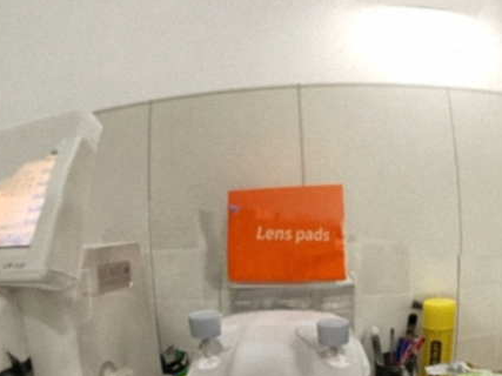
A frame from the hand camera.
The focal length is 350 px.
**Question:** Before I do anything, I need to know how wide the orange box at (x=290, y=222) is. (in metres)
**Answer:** 0.191 metres.

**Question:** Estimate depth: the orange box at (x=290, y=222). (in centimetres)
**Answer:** 54.6 centimetres.

